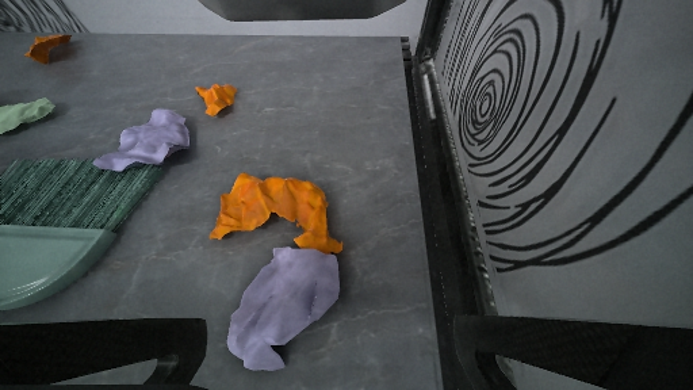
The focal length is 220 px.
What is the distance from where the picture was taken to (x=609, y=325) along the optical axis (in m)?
0.04

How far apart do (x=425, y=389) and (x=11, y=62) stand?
0.62m

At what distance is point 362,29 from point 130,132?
35.4cm

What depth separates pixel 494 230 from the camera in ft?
0.56

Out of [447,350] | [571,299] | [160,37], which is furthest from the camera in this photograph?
[160,37]

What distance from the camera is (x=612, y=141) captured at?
96mm

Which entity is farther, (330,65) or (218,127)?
(330,65)

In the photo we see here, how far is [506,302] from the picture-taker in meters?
0.15

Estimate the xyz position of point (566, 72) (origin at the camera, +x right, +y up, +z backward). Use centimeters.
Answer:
(12.3, 6.8, -12.0)

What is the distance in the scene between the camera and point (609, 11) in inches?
3.96

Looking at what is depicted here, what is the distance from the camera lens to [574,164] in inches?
4.41

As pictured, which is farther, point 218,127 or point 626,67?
point 218,127

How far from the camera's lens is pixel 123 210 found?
0.548 feet

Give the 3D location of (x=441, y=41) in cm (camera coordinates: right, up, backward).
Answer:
(14.9, 24.0, -33.8)

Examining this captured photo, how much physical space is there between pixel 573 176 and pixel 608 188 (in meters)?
0.02

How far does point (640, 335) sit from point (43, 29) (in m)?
0.80

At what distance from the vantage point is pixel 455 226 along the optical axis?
205 mm
